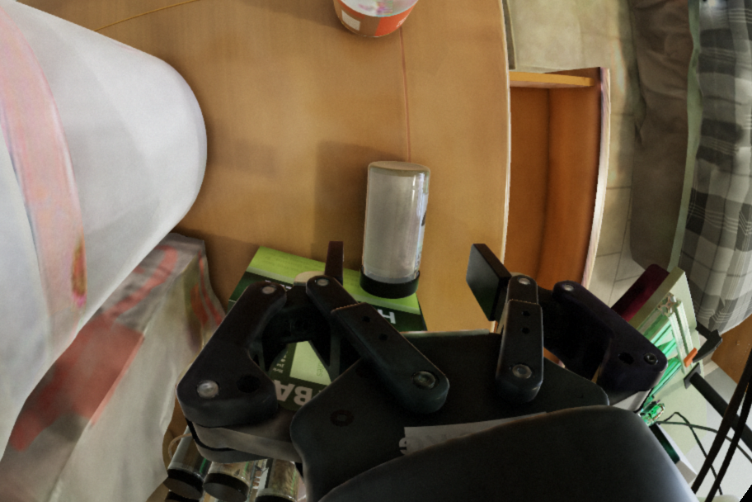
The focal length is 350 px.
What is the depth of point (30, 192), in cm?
7.1
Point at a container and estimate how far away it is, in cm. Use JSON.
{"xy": [378, 20], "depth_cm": 17.7}
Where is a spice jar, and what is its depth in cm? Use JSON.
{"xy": [402, 202], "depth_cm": 21.7}
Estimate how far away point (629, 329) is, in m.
0.080
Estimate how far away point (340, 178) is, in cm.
25.9
